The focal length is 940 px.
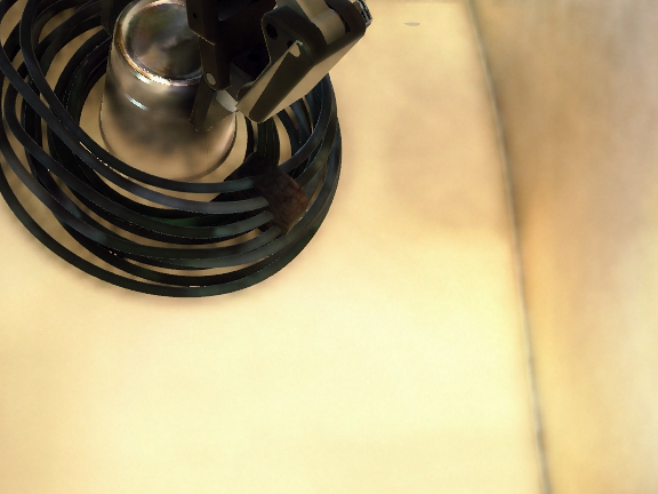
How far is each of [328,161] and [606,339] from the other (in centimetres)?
15.8

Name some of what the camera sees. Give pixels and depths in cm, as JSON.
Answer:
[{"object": "black cable coil", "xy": [291, 192], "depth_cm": 41.0}]

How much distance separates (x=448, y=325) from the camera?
0.442 m

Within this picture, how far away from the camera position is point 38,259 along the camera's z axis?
416 mm

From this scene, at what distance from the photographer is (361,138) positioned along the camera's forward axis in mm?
467

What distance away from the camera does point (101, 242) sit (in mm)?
401

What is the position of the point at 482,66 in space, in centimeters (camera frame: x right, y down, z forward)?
(8.1, -9.5, 49.5)

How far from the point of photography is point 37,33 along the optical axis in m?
0.432

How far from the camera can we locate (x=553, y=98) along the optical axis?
42.8cm

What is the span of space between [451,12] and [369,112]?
8.2cm

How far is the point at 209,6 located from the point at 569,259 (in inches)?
7.54

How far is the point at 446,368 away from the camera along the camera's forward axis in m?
0.435

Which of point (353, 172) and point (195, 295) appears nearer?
point (195, 295)

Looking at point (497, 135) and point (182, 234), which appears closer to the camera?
point (182, 234)

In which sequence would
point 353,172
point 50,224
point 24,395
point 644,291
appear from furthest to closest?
point 353,172, point 50,224, point 24,395, point 644,291

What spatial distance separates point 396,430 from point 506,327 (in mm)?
75

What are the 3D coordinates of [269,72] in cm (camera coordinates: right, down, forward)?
(-2.0, -5.9, 32.1)

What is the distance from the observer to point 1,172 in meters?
0.418
